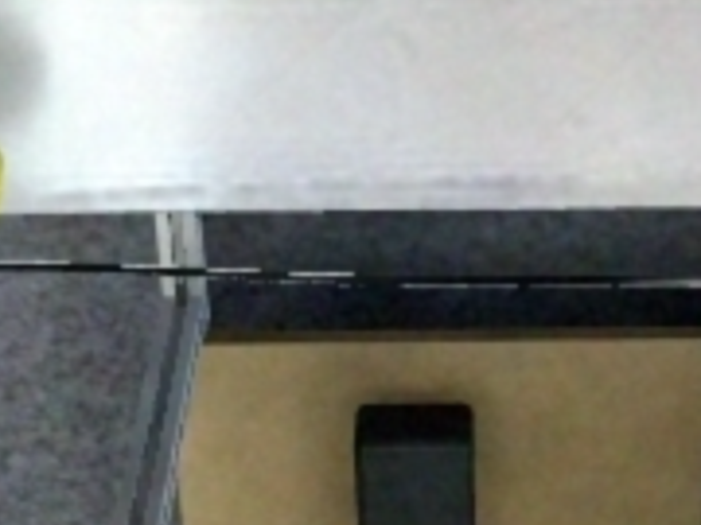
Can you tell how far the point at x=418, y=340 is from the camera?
It's 103.6 centimetres away.
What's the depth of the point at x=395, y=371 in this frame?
The depth is 104.5 centimetres.
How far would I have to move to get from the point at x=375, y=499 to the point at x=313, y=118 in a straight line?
About 71.4 centimetres apart.
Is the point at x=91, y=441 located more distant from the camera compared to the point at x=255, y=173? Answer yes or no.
Yes
